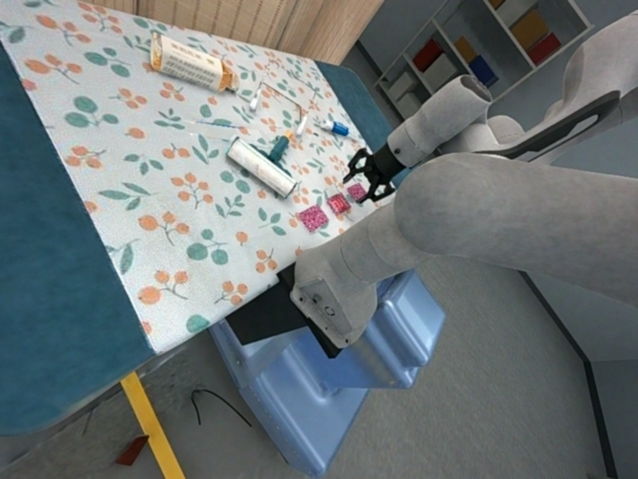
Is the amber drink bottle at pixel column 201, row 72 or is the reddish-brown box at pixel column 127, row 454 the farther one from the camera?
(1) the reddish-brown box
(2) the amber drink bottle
(1) the reddish-brown box
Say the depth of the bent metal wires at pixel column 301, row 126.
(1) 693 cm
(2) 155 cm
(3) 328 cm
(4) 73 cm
(4) 73 cm
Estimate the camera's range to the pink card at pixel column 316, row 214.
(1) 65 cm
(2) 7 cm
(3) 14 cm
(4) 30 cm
(1) 65 cm
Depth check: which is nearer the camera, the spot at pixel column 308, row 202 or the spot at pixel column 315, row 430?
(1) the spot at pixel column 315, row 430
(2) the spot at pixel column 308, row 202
(2) the spot at pixel column 308, row 202
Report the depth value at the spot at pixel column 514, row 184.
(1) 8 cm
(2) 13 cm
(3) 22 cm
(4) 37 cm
(3) 22 cm
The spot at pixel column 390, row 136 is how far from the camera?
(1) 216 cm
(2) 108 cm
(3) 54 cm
(3) 54 cm
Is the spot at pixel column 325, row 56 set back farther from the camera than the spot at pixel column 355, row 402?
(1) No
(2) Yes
(2) Yes
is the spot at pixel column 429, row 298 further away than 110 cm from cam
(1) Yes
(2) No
(2) No
